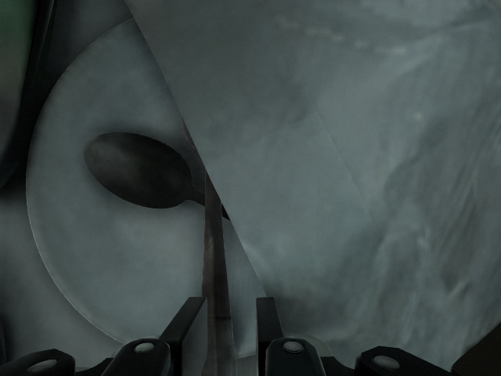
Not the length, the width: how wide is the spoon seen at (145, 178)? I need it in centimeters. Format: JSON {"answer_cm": 3.4}
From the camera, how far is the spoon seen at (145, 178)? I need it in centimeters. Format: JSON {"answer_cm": 14.2}
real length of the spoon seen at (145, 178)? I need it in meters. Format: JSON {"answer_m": 0.056}
